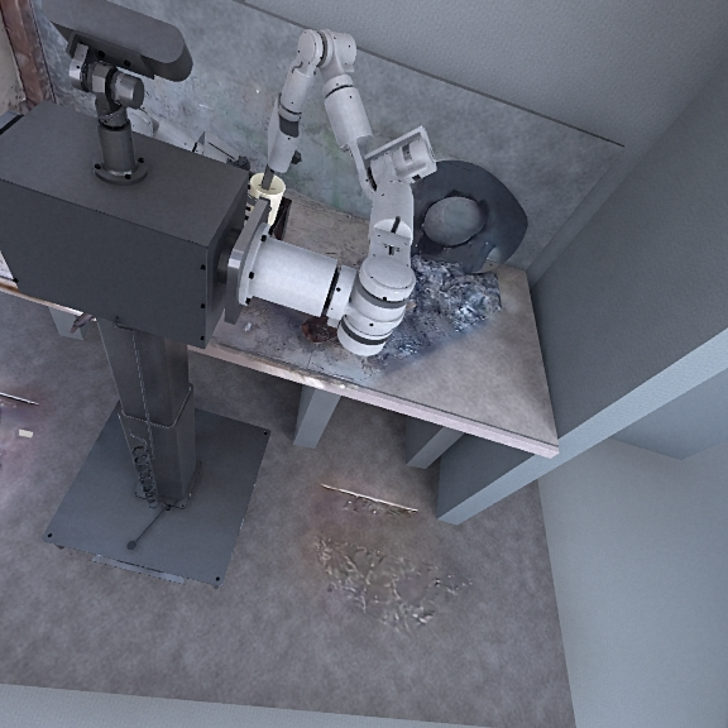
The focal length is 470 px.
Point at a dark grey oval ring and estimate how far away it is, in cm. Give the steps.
Position in the image: (444, 183)
Edges: (455, 264), (482, 168)
Apparent size = sqrt((482 - 455)^2 + (264 - 168)^2) = 100 px
Actual size ≈ 31.8 cm
Distance from the camera = focal length * actual size / apparent size = 470 * 31.8 / 100 = 149.5 cm
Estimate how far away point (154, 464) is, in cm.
133.5
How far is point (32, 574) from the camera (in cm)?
162.5
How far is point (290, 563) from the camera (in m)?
1.855
